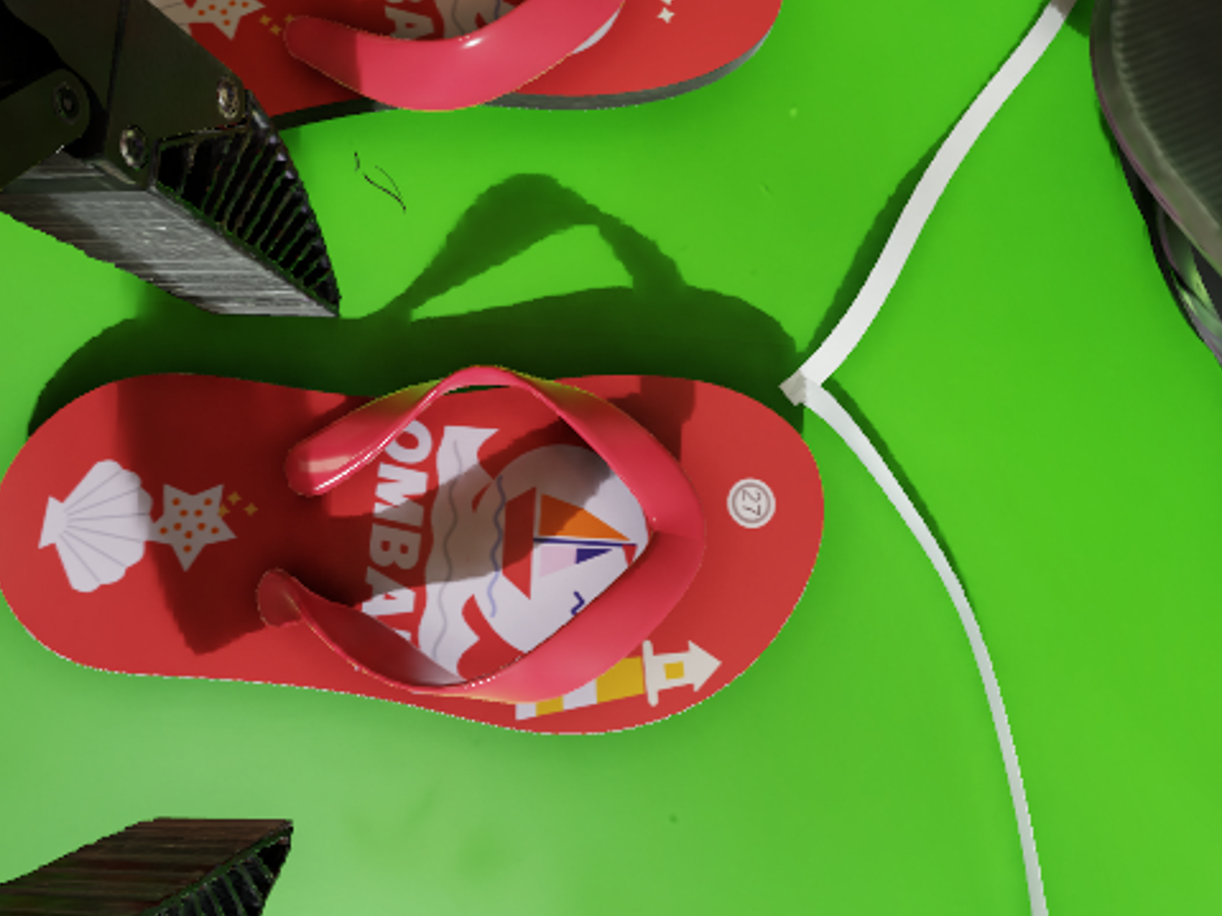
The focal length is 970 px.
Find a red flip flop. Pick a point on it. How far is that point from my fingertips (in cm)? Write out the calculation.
Where the fingertips would meet: at (281, 552), depth: about 18.9 cm
Red flip flop: at (526, 616), depth: about 20.8 cm
Forward = object depth - fingertip depth = 20.8 - 18.9 = 1.9 cm
Right of the fingertips: about 4.5 cm
Down from the fingertips: about 1.8 cm
Distance = sqrt(forward^2 + right^2 + down^2) = sqrt(1.9^2 + 4.5^2 + 1.8^2) = 5.2 cm
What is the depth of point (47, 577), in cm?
19.3
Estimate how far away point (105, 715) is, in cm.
20.2
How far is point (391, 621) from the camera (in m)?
0.203
